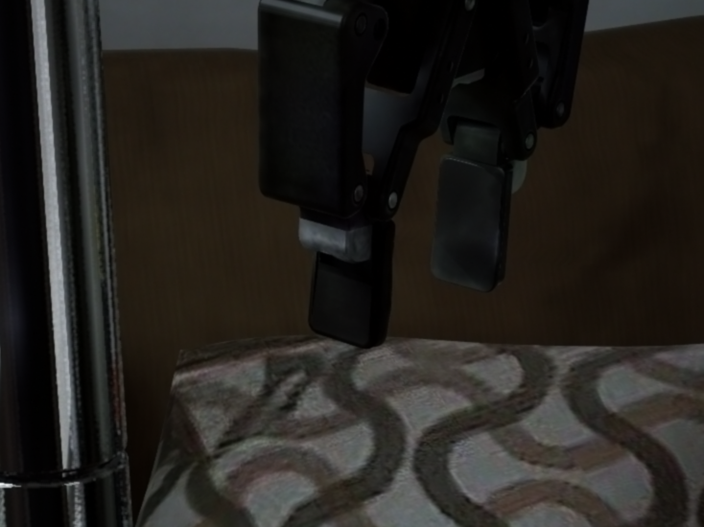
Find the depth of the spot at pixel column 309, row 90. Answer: 0.79 m
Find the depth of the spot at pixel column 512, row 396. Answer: 1.98 m
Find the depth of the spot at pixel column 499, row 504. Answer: 1.84 m
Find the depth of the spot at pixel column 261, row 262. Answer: 2.14 m
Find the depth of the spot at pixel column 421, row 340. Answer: 2.03 m
